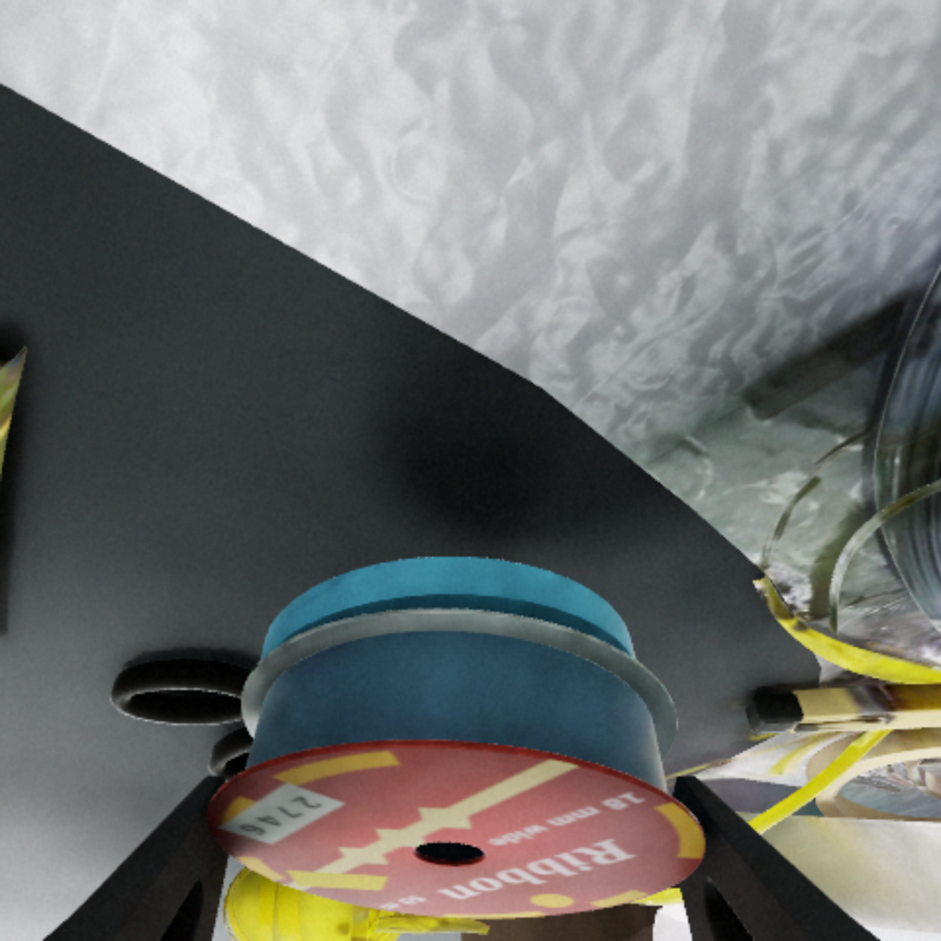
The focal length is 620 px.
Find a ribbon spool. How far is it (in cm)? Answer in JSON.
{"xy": [422, 732], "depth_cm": 8.0}
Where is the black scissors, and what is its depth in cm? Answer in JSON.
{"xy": [210, 710], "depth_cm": 21.3}
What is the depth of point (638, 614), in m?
0.192
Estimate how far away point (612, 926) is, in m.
0.312
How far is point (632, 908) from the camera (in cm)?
30.7
